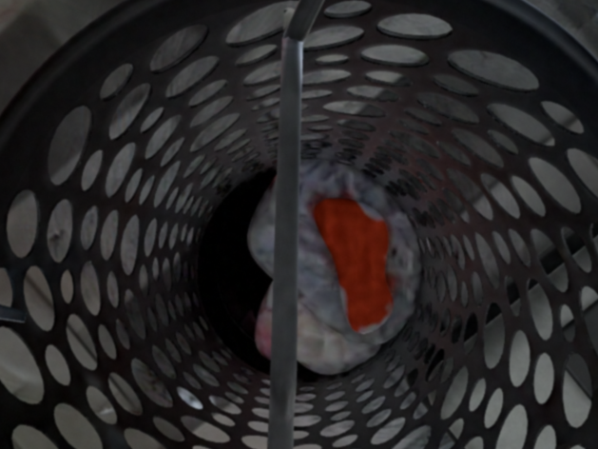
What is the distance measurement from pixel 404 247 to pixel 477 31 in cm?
48.6

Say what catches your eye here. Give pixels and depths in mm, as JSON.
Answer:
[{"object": "light garment", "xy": [328, 343], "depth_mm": 870}, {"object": "black laundry basket", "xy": [132, 30], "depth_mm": 372}, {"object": "orange garment", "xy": [364, 250], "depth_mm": 819}]

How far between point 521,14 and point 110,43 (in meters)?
0.22

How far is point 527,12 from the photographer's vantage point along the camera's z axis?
1.185ft

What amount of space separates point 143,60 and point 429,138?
0.961ft

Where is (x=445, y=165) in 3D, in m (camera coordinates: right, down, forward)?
(0.138, -0.056, 0.634)

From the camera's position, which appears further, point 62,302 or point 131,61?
point 62,302

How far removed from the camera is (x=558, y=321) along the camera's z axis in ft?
1.69

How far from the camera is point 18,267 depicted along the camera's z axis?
42.4 cm

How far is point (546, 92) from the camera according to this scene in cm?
40.5

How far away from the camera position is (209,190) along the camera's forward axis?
0.79 m

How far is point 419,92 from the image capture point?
1.719ft

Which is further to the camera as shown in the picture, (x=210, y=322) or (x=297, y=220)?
(x=210, y=322)

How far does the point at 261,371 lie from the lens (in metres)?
0.87

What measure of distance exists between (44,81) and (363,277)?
1.732 feet

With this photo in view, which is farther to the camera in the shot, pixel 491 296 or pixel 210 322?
pixel 210 322

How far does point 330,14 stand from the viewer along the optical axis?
42.6 cm

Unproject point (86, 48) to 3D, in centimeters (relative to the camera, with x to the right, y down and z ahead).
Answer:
(-11.6, -9.6, 36.3)
